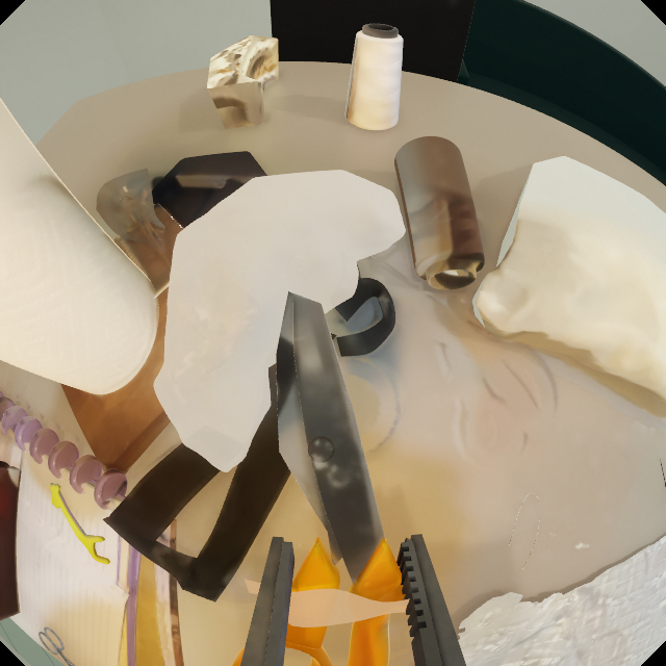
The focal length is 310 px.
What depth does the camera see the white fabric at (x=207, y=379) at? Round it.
~15 centimeters
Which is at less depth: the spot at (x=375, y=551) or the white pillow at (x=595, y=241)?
the spot at (x=375, y=551)
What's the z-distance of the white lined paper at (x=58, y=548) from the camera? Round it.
~13 centimeters
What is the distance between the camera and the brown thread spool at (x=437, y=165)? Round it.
~18 centimeters
